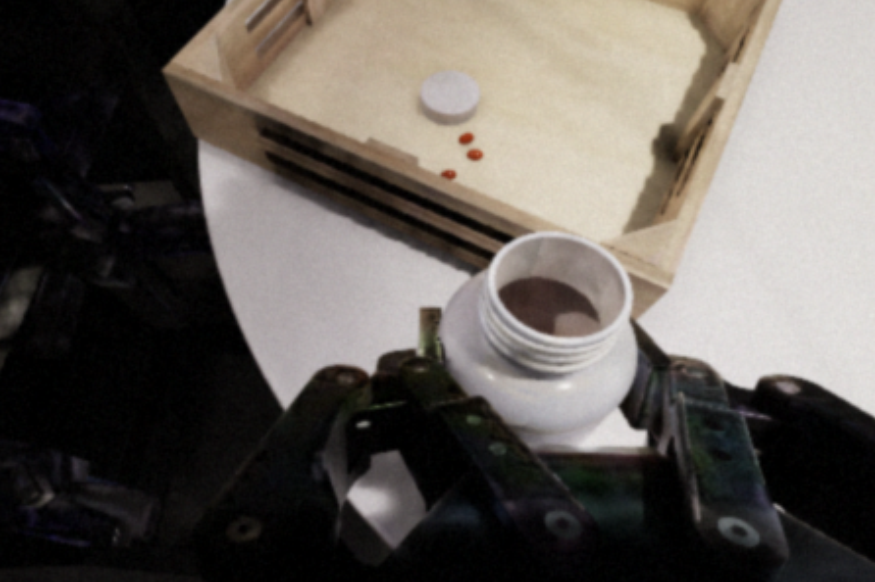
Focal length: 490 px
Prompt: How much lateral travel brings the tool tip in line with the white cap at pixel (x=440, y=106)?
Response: For the white cap at pixel (x=440, y=106): 0.8 inches left.

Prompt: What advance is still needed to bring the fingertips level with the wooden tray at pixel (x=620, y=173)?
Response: Around 6.9 inches to go.

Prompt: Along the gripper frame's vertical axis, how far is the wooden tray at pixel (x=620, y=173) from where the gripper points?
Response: For the arm to point straight at the wooden tray at pixel (x=620, y=173), its up/down shift in the gripper's own frame is 1.1 inches up.

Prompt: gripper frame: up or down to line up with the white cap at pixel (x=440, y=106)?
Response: In the tool frame, the vertical direction toward the white cap at pixel (x=440, y=106) is up.

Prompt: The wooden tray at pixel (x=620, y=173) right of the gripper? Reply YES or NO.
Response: YES.

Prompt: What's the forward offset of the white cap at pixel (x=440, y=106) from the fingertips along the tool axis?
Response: 8.0 inches or so.

